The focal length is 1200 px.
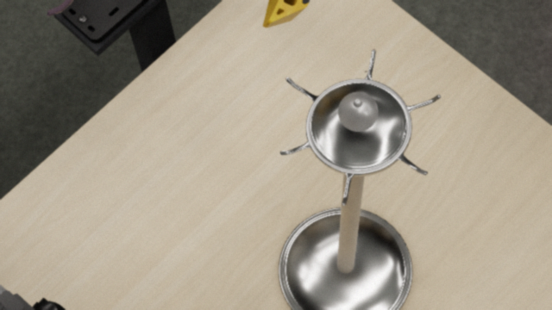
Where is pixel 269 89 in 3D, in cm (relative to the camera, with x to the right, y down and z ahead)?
(-0.8, -7.8, 143.8)

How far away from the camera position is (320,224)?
1.36 metres

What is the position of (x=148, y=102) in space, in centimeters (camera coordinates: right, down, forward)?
(-15.2, -6.2, 143.8)

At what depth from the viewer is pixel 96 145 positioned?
1.42 metres

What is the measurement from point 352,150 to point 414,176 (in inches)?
16.85

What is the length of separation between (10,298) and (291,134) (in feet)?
1.71

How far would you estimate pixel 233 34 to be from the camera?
1470 mm

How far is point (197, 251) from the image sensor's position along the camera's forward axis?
1.36m

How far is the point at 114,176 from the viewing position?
1.40m

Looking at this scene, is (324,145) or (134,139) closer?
(324,145)

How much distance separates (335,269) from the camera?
132.6 cm

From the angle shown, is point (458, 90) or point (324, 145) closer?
point (324, 145)

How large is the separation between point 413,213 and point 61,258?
0.40m

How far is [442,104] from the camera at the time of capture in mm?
1421

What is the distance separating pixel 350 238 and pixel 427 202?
7.42 inches

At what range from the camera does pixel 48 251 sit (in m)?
1.37

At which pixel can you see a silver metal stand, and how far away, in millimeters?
(323, 259), 1333 millimeters
